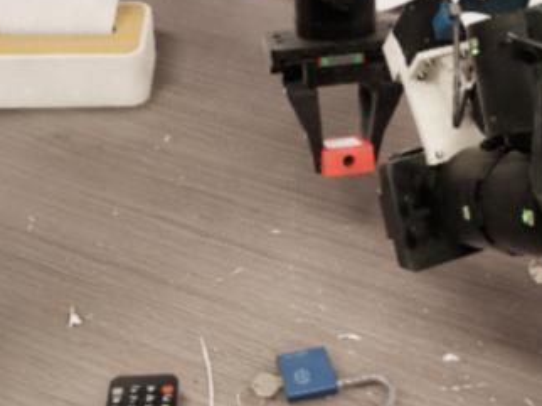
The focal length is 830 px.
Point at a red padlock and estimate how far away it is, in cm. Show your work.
Position in the image: (352, 154)
Endpoints: (321, 158), (373, 152)
Apparent size = √((373 - 321)² + (158 - 152)²) = 52 px
Actual size ≈ 3.9 cm
Distance from the camera = focal length × actual size / apparent size = 830 × 3.9 / 52 = 62.2 cm
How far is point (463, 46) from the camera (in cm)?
47.0
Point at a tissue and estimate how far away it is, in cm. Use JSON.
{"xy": [59, 14], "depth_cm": 84.3}
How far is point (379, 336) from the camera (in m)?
0.62
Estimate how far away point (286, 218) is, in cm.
72.5
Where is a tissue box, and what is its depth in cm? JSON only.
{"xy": [86, 78], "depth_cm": 82.2}
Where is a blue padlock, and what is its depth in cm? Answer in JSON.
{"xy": [307, 364], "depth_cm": 57.7}
